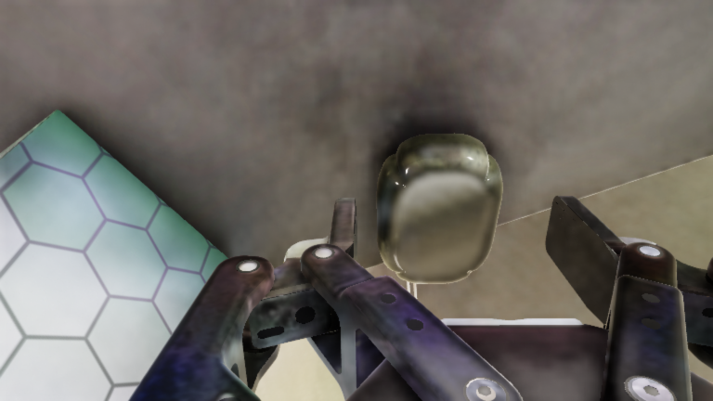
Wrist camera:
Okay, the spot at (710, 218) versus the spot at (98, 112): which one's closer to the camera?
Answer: the spot at (98, 112)
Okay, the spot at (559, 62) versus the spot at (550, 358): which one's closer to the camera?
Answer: the spot at (550, 358)
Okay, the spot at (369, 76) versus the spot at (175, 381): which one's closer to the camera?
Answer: the spot at (175, 381)
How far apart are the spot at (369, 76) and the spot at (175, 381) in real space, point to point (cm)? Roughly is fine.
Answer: approx. 11 centimetres
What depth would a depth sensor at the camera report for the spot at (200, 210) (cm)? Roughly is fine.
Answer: approx. 20 centimetres
